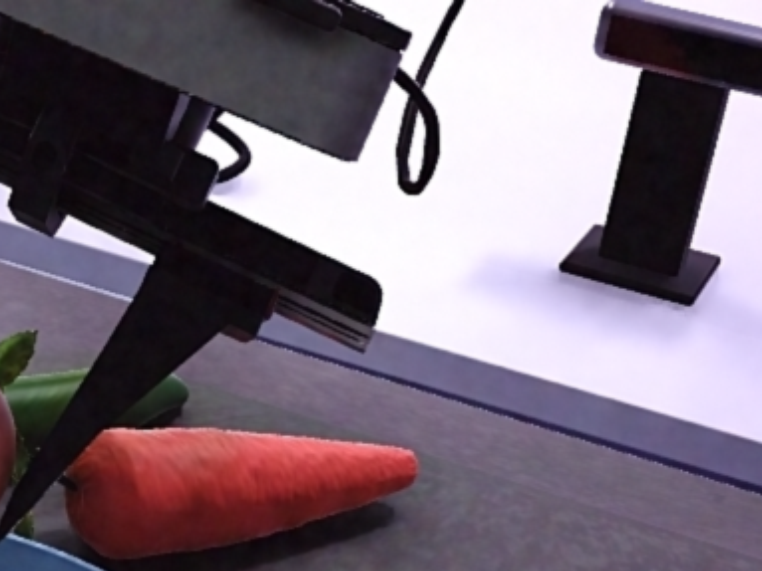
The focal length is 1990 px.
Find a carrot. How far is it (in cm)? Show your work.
Pixel: (174, 480)
Opposite edges: (237, 432), (237, 543)
Size in the image = 543 − 432 = 111 px
Physical size ≈ 3.5 cm
Depth = focal length × physical size ÷ size in the image = 1990 × 3.5 ÷ 111 = 62.7 cm
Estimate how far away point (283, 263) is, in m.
0.478
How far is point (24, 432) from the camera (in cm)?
65.7
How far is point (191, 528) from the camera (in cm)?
61.7
